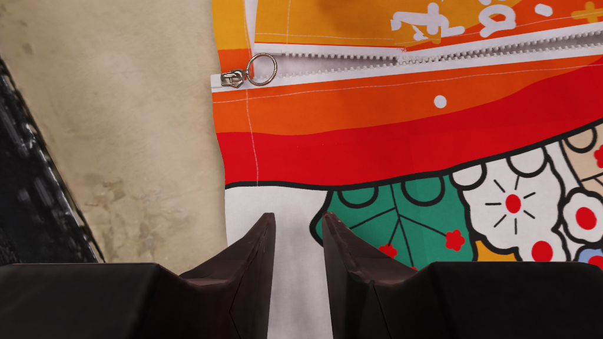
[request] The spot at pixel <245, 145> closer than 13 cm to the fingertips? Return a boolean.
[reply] True
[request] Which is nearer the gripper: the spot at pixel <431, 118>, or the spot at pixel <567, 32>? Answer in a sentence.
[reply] I'd say the spot at pixel <431, 118>.
